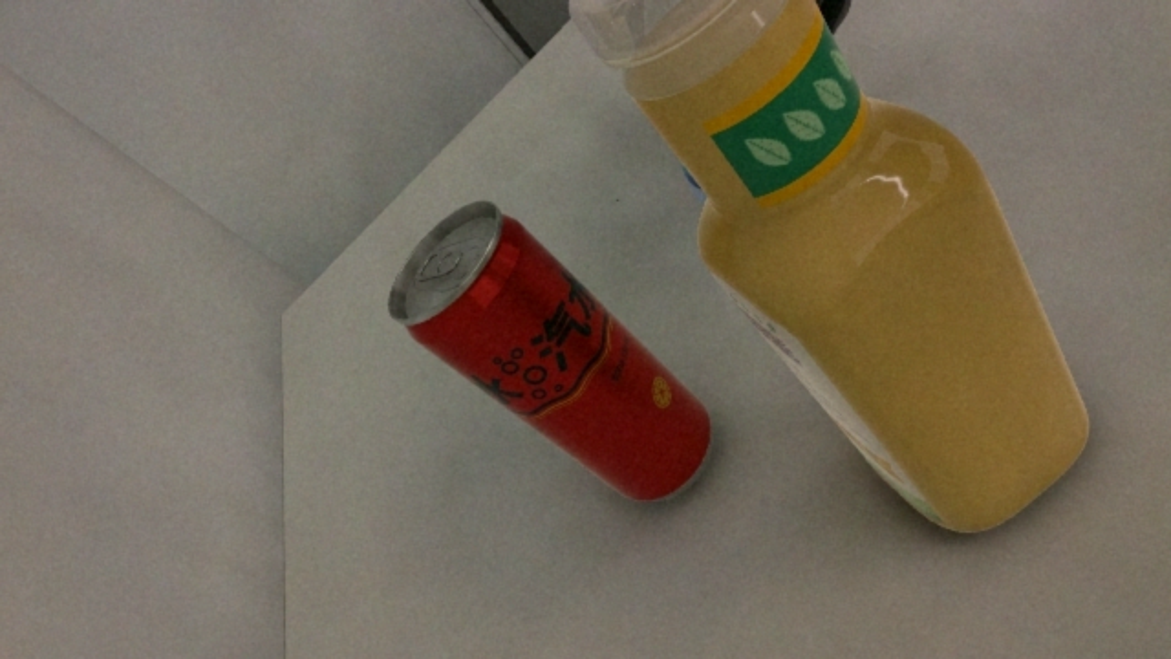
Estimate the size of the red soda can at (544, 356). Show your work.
True span ~ 15.0 cm
Edge pixels: (422, 238), (684, 490)
Apparent span = sqrt((684 - 422)**2 + (490 - 238)**2) = 364 px
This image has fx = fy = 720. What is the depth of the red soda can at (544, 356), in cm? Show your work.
Distance = focal length * true span / apparent span = 720 * 15.0 / 364 = 29.7 cm
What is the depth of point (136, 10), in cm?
77.5
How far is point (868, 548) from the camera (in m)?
0.254
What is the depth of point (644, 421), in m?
0.287
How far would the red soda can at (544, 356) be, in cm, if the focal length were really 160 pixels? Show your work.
Distance = focal length * true span / apparent span = 160 * 15.0 / 364 = 6.6 cm
